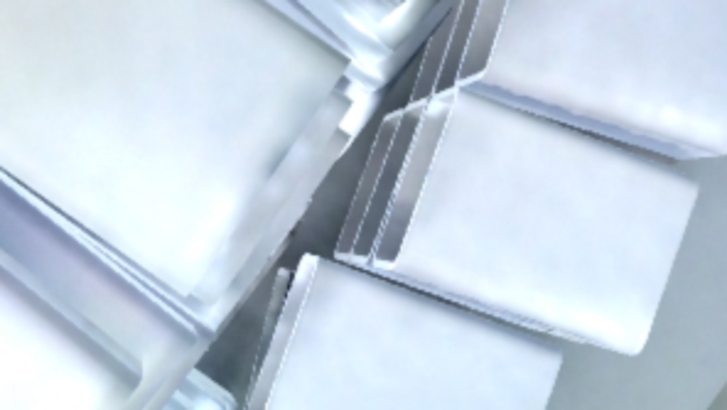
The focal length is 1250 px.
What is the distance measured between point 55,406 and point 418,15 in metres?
0.071

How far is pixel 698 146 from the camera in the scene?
22.7cm

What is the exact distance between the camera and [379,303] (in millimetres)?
215

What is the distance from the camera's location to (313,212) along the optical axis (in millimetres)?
282

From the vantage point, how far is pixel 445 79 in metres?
0.262

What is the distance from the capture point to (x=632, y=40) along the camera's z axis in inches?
8.78

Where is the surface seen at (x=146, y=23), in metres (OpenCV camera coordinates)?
(-0.025, -0.021, 0.141)

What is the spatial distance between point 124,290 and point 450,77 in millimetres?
117

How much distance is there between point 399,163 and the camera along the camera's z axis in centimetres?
26.1

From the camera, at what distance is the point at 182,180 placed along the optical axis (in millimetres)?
142

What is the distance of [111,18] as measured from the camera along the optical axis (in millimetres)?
141

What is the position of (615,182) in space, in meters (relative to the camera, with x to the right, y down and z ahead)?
(0.043, -0.004, 0.222)

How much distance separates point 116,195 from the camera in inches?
5.53

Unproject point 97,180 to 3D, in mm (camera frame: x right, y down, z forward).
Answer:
(-30, -3, 140)
